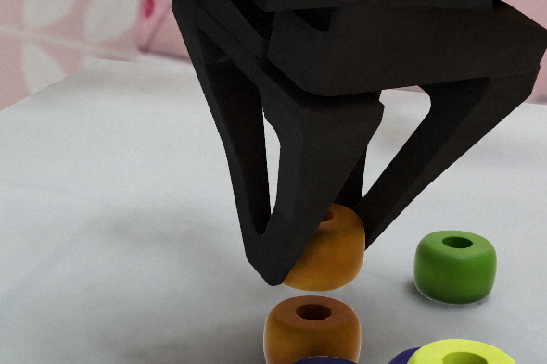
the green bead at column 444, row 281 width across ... 28 mm.
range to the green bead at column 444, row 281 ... 362 mm.
